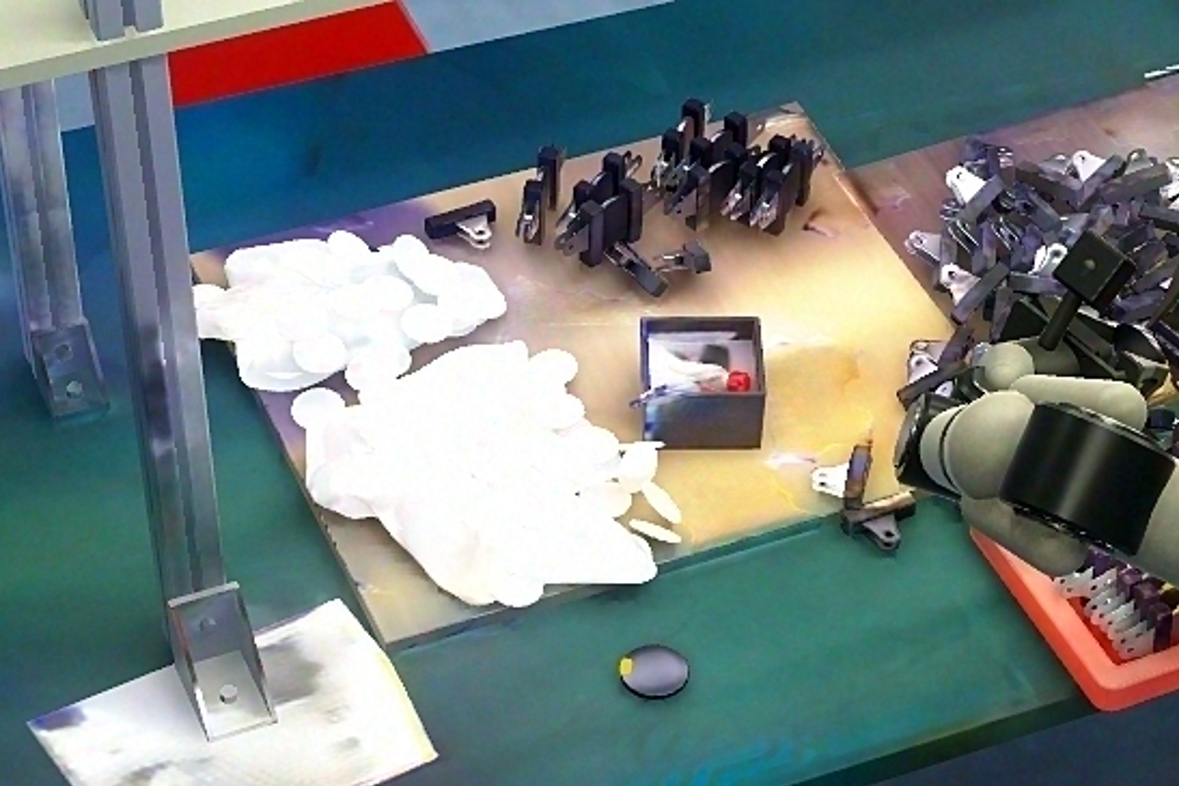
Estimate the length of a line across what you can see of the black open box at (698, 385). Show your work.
Physical size ≈ 10.9 cm
Endpoints: (698, 317), (698, 450)
Size in the image = 450 − 317 = 133 px
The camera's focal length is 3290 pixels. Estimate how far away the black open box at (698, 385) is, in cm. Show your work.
Distance = focal length × physical size ÷ size in the image = 3290 × 10.9 ÷ 133 = 269.6 cm
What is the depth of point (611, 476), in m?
2.58
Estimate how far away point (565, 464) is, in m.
2.56
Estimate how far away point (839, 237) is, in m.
2.80
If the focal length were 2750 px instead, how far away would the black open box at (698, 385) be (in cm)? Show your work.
Distance = focal length × physical size ÷ size in the image = 2750 × 10.9 ÷ 133 = 225.4 cm
